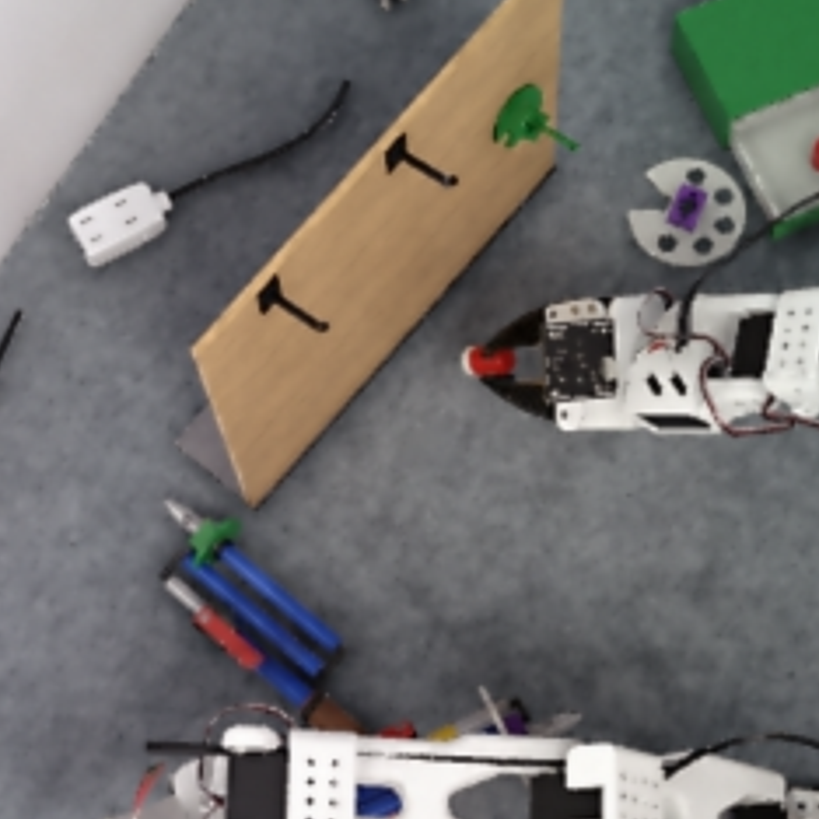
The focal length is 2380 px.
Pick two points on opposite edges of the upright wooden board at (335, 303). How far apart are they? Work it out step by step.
Real size ≈ 30.3 cm
Opposite edges: (196, 463), (559, 48)
Apparent size = √((559 - 196)² + (463 - 48)²) = 551 px
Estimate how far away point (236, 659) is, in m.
1.270
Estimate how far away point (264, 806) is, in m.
1.008
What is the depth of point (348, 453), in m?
1.305
